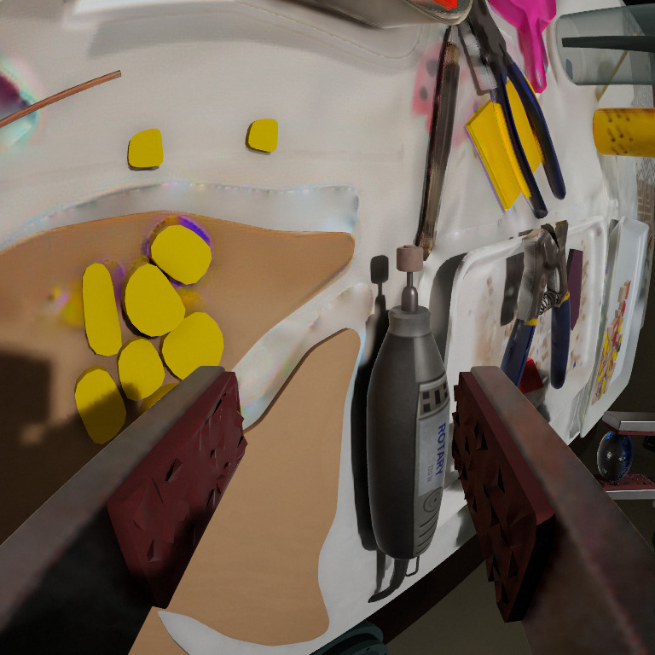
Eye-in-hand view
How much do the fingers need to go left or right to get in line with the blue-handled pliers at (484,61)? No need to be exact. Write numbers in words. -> Right: three inches.
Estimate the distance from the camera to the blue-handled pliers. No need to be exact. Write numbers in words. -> Nine inches.
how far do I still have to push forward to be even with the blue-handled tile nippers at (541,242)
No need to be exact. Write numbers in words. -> Eight inches.
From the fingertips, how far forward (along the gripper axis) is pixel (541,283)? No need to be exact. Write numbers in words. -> Nine inches.
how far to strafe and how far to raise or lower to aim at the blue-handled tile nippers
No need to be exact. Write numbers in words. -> Right: five inches, up: one inch.
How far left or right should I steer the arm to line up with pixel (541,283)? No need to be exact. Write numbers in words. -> Right: five inches.
